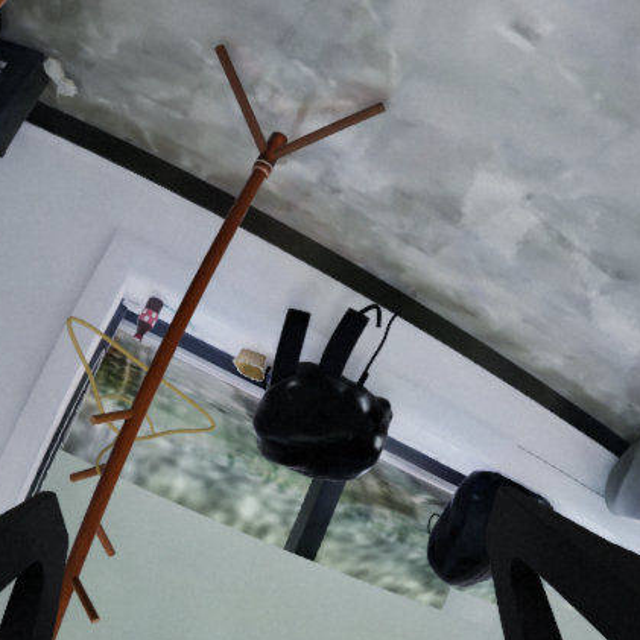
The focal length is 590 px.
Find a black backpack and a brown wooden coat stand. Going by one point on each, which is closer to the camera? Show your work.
Black backpack: pixel (329, 417), depth: about 165.3 cm
Brown wooden coat stand: pixel (164, 354), depth: about 109.4 cm
Depths: 109.4 < 165.3
Closer to the camera: brown wooden coat stand
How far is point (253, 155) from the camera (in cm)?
152.6
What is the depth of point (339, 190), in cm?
153.1
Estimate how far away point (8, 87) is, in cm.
130.5
